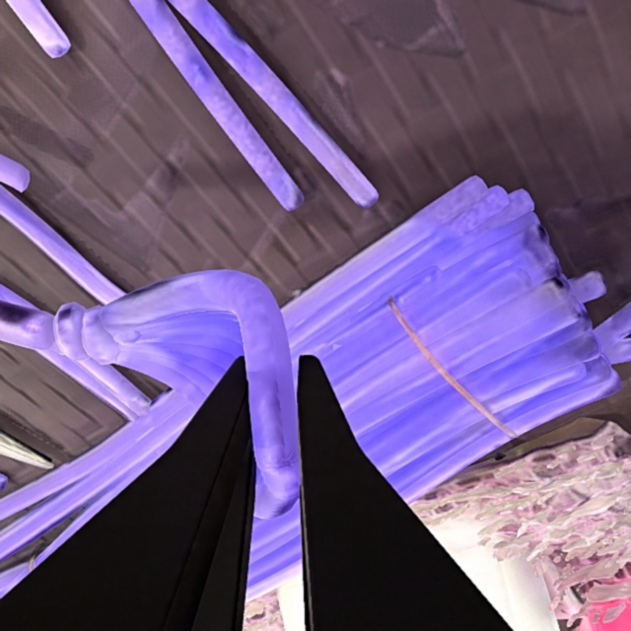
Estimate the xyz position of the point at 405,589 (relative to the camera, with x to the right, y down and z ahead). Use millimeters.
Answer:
(8, 25, 65)

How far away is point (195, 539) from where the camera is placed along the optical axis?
73mm

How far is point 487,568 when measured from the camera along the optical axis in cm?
28.8

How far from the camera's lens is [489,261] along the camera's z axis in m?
0.200

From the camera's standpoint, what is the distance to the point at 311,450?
9.0 cm

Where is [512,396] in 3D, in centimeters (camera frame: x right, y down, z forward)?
(5.7, 2.4, 20.3)

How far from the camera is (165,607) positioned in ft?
0.206

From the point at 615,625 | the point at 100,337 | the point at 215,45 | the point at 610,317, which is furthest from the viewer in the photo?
the point at 615,625

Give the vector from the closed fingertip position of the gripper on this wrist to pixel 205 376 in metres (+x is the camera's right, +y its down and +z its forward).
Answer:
(-0.016, 0.000, 0.015)

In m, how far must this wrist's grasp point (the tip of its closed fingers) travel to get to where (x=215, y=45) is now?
0.089

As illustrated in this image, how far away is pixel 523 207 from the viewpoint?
7.76 inches

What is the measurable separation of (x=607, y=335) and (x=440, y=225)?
73 millimetres

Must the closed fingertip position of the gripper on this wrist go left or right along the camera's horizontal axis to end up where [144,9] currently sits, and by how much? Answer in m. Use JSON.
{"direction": "left", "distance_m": 0.033}

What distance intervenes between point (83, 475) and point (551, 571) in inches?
8.04

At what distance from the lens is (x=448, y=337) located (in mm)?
200

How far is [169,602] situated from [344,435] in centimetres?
3.6

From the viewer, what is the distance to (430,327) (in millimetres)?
204

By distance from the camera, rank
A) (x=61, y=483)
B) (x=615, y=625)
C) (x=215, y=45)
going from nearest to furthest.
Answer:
(x=215, y=45), (x=61, y=483), (x=615, y=625)

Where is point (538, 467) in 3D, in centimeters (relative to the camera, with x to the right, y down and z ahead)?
(7.8, 5.3, 24.5)

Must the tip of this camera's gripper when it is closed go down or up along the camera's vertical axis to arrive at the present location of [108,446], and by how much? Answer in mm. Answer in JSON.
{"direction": "down", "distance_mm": 36}

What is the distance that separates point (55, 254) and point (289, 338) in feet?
0.247

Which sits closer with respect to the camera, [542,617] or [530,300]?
[530,300]

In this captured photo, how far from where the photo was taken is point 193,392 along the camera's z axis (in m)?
0.142

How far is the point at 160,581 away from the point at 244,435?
1.59 inches

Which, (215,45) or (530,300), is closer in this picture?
(215,45)

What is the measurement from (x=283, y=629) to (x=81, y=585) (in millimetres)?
285

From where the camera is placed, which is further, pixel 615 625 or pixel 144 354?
pixel 615 625
